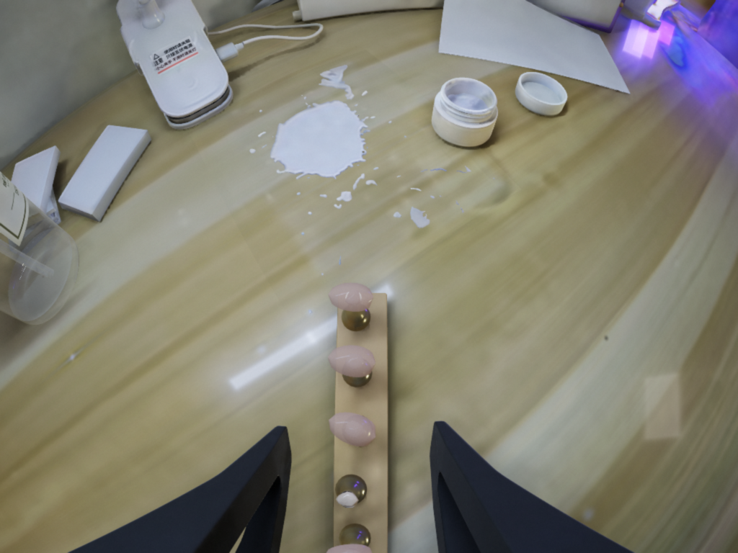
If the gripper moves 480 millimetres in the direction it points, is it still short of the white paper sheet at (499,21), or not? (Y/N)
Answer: N
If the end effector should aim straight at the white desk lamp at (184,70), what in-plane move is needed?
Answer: 110 millimetres to the left and 132 millimetres up, then it's aligned.
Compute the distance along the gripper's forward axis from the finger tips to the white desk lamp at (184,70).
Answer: That'd be 139 millimetres.
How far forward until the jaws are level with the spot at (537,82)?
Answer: Still 166 millimetres.
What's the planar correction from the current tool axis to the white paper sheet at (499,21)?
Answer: Move 102 millimetres to the right and 184 millimetres up to align with the white paper sheet at (499,21).
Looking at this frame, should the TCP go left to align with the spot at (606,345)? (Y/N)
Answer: N
